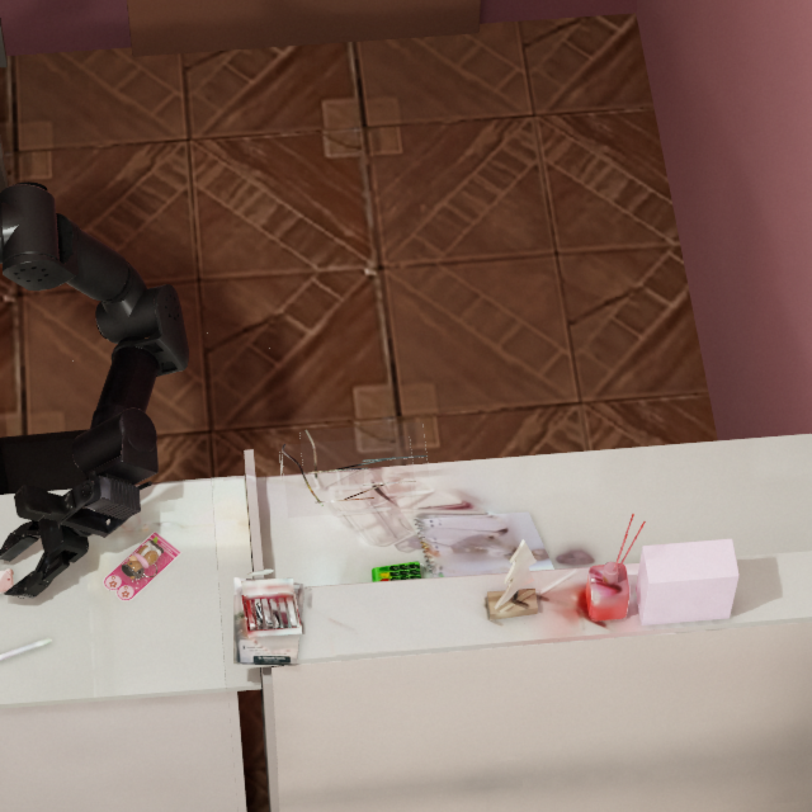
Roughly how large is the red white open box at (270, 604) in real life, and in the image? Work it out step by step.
Actual span ≈ 8.7 cm
Opposite edges: (269, 579), (273, 635)
Span in pixels = sqrt((273 - 269)^2 + (635 - 579)^2) = 56 px
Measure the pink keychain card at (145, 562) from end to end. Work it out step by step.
Actual span ≈ 12.2 cm
Opposite edges: (115, 591), (168, 541)
Span in pixels = sqrt((168 - 115)^2 + (591 - 541)^2) = 73 px
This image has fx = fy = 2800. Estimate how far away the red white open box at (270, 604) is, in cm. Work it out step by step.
Distance = focal length * actual span / span in pixels = 2800 * 8.7 / 56 = 435.0 cm
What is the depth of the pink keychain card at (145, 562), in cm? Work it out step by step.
Distance = focal length * actual span / span in pixels = 2800 * 12.2 / 73 = 467.9 cm
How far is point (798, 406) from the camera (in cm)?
501.5
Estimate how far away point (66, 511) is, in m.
4.334
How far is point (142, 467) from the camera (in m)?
4.338
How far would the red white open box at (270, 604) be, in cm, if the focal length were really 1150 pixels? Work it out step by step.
Distance = focal length * actual span / span in pixels = 1150 * 8.7 / 56 = 178.7 cm
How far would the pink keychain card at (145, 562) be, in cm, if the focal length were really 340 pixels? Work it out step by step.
Distance = focal length * actual span / span in pixels = 340 * 12.2 / 73 = 56.8 cm
